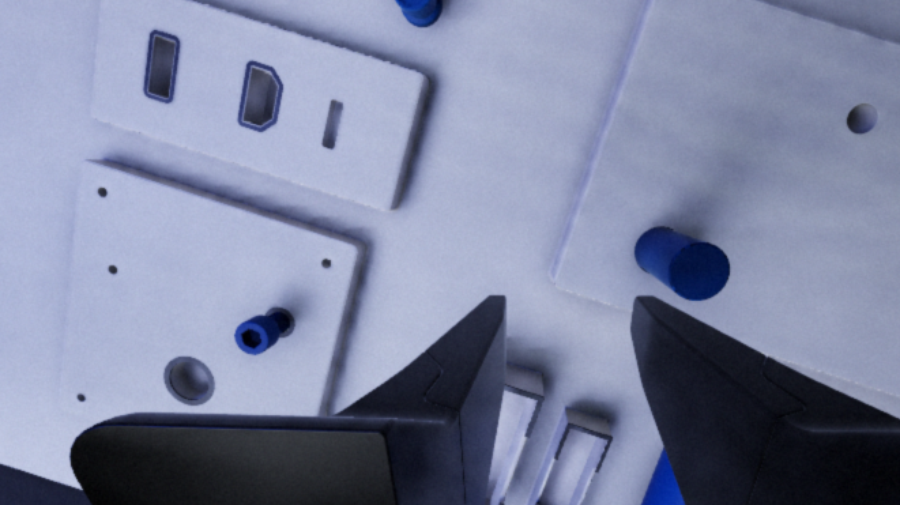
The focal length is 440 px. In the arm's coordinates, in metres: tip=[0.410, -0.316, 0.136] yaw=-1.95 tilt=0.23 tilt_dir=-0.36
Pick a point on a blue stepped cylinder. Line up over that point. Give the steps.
Blue stepped cylinder: pixel (413, 0)
Spot straight below the gripper: (551, 265)
Gap right in the image ≈ -0.047 m
Gap up in the image ≈ 0.090 m
Image right, in the arm's axes = (cos(yaw), sin(yaw)) = (cos(-1.95), sin(-1.95)) = (-0.370, -0.929)
Image up, in the arm's axes = (-sin(yaw), cos(yaw)) = (0.929, -0.370)
Move = gap right * image right + gap up * image up = -0.047 * (-0.370, -0.929) + 0.090 * (0.929, -0.370) = (0.101, 0.010) m
Target = tip + move = (0.410, -0.316) + (0.101, 0.010) = (0.511, -0.306) m
Length of the move = sqrt(0.101^2 + 0.010^2) = 0.101 m
Lined up before moving (within 0.02 m)? 0.101 >= 0.02, so no
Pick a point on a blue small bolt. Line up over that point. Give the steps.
Blue small bolt: pixel (268, 331)
Spot straight below the gripper: (551, 265)
Gap right in the image ≈ -0.100 m
Gap up in the image ≈ -0.018 m
Image right, in the arm's axes = (cos(yaw), sin(yaw)) = (cos(-1.95), sin(-1.95)) = (-0.370, -0.929)
Image up, in the arm's axes = (-sin(yaw), cos(yaw)) = (0.929, -0.370)
Move = gap right * image right + gap up * image up = -0.100 * (-0.370, -0.929) + (-0.018) * (0.929, -0.370) = (0.020, 0.100) m
Target = tip + move = (0.410, -0.316) + (0.020, 0.100) = (0.430, -0.216) m
Length of the move = sqrt(0.020^2 + 0.100^2) = 0.102 m
Lined up before moving (within 0.02 m)? 0.102 >= 0.02, so no
